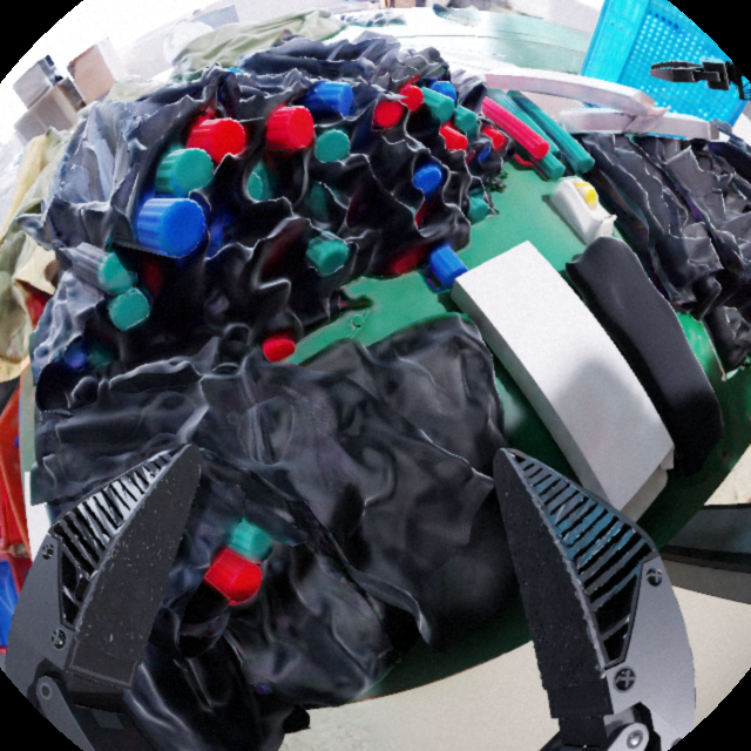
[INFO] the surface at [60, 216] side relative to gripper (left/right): Left.
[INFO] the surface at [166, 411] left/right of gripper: Left.
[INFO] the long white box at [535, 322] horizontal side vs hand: Right.
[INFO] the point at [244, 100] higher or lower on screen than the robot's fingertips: Higher.
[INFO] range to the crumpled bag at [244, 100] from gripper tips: 0.267 meters.
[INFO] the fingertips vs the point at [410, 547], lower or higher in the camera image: Higher.
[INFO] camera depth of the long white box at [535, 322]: 0.327 meters.
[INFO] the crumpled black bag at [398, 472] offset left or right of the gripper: Right: 0.027 meters.
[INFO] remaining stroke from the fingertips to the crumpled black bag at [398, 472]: 0.066 meters.
